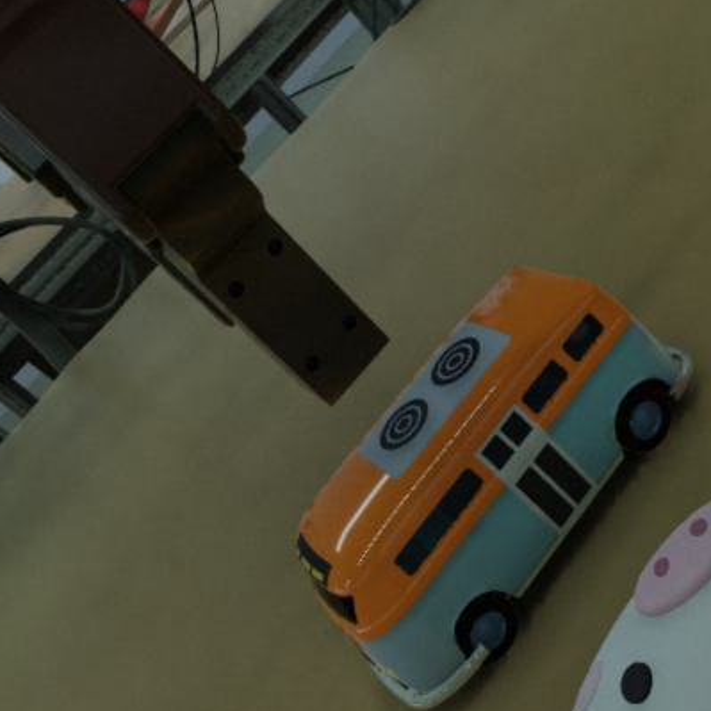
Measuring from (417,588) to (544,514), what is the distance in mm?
41

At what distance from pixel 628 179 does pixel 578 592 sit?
0.617 feet

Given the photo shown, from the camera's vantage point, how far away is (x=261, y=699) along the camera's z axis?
343 mm

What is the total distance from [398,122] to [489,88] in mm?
91

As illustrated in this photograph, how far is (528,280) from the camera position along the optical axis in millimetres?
288

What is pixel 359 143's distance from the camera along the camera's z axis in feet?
2.215

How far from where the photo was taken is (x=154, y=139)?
0.165 m

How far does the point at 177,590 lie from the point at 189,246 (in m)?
0.278

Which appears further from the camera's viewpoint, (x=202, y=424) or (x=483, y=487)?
(x=202, y=424)

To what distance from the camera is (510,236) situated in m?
0.432

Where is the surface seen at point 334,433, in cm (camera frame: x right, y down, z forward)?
(-0.9, 3.3, 42.7)

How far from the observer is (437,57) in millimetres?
682

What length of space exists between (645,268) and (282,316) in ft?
0.598

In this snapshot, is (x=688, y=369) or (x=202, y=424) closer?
(x=688, y=369)

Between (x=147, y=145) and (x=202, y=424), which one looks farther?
(x=202, y=424)

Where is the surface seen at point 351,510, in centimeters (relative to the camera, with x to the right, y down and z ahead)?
(-0.1, 4.1, 27.1)

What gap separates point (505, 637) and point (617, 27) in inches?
13.70

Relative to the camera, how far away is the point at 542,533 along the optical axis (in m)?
0.274

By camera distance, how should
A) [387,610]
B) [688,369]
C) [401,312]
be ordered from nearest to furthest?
[387,610] < [688,369] < [401,312]

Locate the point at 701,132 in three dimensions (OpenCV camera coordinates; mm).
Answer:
(137, -88, 377)

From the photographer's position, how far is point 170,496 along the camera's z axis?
504 mm

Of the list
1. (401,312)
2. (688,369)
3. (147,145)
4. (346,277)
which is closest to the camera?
(147,145)

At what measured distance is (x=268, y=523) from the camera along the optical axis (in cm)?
41.7
